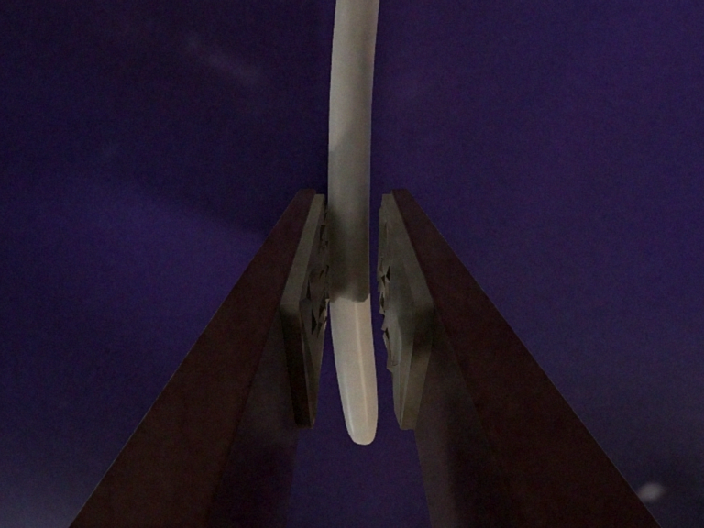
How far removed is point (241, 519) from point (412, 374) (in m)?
0.02

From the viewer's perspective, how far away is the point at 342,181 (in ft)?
0.20

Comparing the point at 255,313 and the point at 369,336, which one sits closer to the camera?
the point at 255,313

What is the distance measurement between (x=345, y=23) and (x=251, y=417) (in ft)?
0.21

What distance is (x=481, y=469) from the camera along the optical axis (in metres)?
0.02

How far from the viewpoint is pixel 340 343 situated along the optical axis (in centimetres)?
6.8

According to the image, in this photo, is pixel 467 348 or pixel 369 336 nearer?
pixel 467 348

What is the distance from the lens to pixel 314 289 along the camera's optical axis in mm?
44

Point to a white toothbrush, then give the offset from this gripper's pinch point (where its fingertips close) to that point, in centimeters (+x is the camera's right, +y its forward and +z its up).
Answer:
[345, 98], offset (-0.2, -1.3, 2.6)

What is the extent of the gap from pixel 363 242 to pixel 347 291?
11 millimetres

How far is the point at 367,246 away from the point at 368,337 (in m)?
0.02

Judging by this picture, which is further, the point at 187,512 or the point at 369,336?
the point at 369,336

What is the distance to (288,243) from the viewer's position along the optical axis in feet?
0.14

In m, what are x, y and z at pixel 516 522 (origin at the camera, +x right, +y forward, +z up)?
(0.009, 0.016, -0.014)

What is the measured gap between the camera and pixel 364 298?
0.221 feet

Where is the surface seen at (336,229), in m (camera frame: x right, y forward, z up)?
(-0.003, 0.063, 0.007)

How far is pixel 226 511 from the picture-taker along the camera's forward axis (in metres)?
0.02

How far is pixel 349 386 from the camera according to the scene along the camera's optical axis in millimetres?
70
